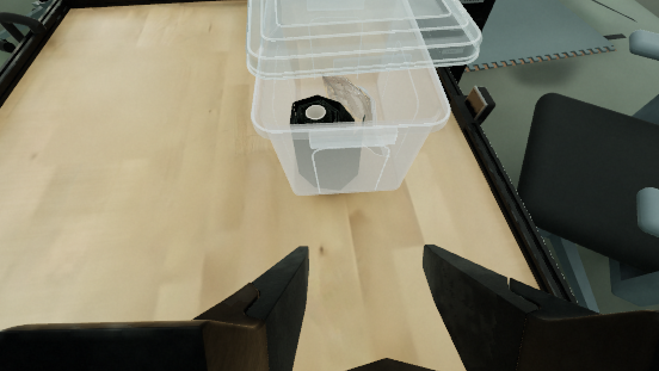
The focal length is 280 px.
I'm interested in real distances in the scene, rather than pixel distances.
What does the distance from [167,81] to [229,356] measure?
1.869 ft

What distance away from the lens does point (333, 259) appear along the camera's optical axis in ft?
1.095

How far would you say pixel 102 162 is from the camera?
1.358 feet

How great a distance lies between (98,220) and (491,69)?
6.401ft

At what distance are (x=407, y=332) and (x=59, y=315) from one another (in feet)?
1.196

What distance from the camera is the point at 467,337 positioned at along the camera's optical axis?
0.259 feet

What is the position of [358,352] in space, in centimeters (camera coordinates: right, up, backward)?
(3.1, -16.7, -28.6)

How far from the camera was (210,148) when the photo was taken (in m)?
0.423

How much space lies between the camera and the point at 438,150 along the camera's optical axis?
1.350 ft

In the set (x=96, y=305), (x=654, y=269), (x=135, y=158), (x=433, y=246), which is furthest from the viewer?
(x=654, y=269)

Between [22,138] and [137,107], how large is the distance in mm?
160

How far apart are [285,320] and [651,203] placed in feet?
2.184

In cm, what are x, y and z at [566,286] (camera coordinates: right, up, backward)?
(25.3, -10.8, -29.1)

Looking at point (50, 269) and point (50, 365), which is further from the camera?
point (50, 269)

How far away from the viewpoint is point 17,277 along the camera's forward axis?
1.098ft

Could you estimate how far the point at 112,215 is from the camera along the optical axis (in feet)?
1.217

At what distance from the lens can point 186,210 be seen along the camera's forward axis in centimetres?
37.2

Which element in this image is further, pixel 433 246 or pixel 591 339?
pixel 433 246

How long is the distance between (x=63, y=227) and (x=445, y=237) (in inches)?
18.54

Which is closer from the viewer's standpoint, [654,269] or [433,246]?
[433,246]

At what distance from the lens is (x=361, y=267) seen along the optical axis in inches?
12.91

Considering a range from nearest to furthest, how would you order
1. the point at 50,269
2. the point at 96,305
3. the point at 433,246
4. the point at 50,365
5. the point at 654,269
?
the point at 50,365
the point at 433,246
the point at 96,305
the point at 50,269
the point at 654,269

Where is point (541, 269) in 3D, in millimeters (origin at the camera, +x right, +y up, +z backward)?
(234, -92, -302)
